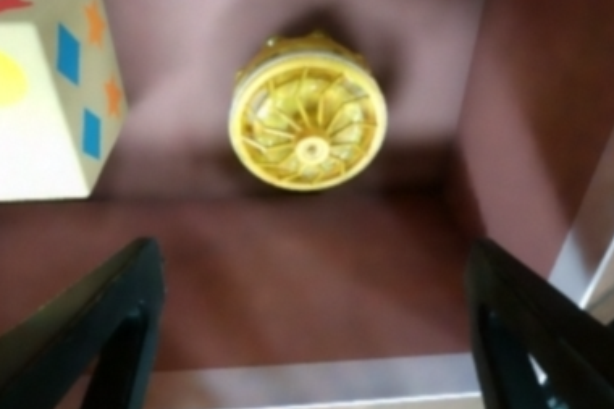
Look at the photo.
Q1. Measure the straight-line distance from the cream toy cube near (16, 91) to the yellow round toy near (299, 126). Measure in cm. No need to be exact.
A1. 7 cm.

Q2. Give your best guess for how wide the yellow round toy near (299, 126) is. Measure in cm. No need to be exact.
A2. 5 cm.

